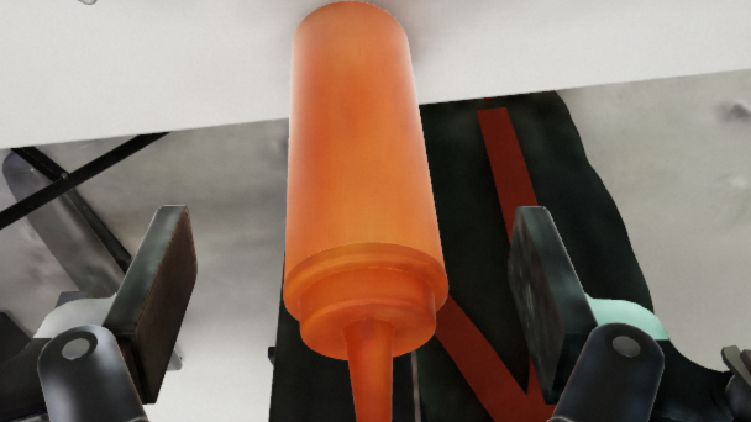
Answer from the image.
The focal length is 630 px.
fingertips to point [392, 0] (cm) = 6.5
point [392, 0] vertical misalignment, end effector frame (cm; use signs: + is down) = -3.9
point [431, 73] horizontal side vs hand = right
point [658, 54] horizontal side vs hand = right
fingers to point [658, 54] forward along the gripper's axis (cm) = 5.4
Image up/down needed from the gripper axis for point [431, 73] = up
